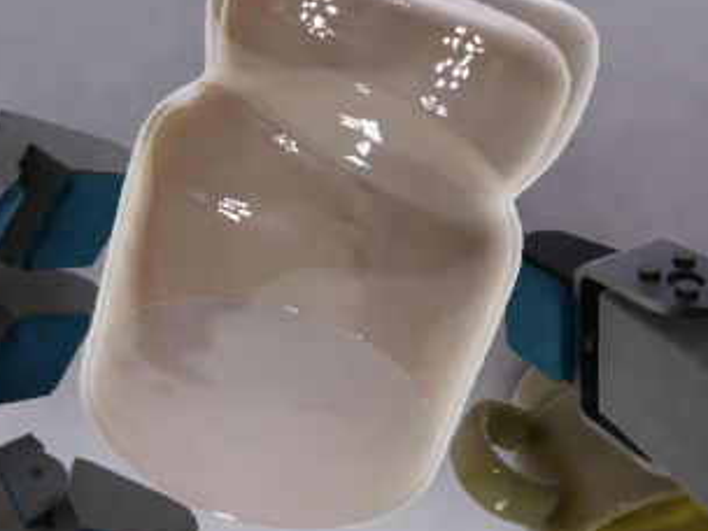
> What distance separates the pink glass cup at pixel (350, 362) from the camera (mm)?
126 mm
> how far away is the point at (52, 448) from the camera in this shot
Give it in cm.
30.3 cm
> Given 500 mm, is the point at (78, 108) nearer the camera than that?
yes
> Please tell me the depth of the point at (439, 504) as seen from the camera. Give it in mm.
331 mm
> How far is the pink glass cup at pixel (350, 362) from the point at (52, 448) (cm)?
21.8 cm
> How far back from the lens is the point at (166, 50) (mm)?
216 mm
